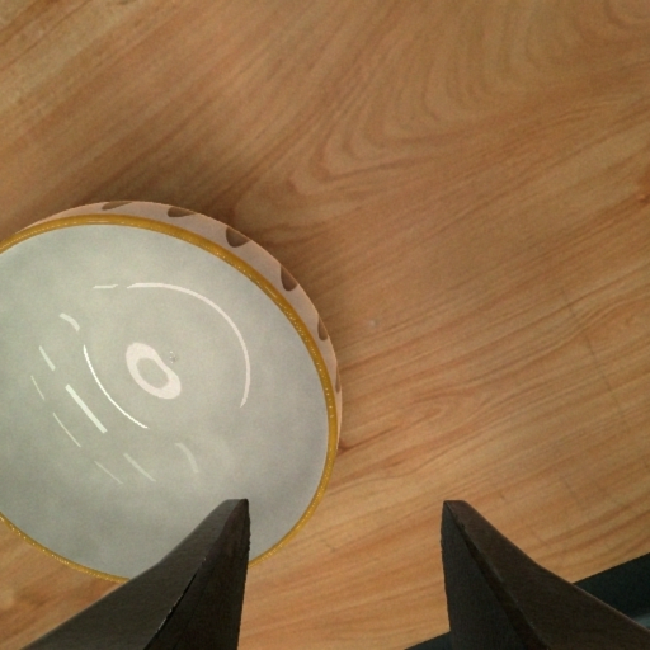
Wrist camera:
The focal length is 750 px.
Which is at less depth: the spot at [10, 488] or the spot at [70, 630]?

The spot at [70, 630].

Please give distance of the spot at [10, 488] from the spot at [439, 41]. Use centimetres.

About 17.8 cm.

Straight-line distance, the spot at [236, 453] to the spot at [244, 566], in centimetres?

About 10.2 cm.

